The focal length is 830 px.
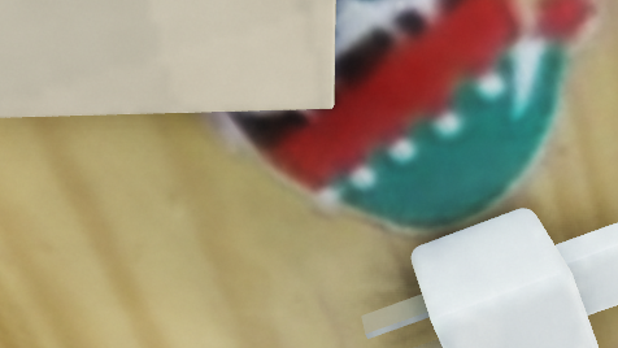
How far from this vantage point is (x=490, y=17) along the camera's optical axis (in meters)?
0.165

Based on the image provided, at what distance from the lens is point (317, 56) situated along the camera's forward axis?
0.135m

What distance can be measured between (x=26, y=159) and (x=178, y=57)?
56mm

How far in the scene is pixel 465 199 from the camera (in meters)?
0.184

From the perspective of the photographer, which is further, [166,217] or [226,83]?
[166,217]

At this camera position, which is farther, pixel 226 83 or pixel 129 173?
pixel 129 173

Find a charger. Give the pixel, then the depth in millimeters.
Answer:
[506, 266], 169 millimeters

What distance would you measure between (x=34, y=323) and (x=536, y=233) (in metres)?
0.113

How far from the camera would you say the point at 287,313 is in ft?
0.641

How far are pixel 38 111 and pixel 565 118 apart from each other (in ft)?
0.347

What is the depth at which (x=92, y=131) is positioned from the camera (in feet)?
0.558

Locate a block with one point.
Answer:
(0, 9)

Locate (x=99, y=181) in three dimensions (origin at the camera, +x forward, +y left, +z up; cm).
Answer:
(17.6, 4.5, -0.2)

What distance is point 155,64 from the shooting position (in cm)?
13.4

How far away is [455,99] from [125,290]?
0.084 metres

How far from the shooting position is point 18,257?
0.183m

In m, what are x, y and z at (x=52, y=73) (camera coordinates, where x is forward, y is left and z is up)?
(0.133, 0.042, 0.016)

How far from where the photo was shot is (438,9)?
0.163m
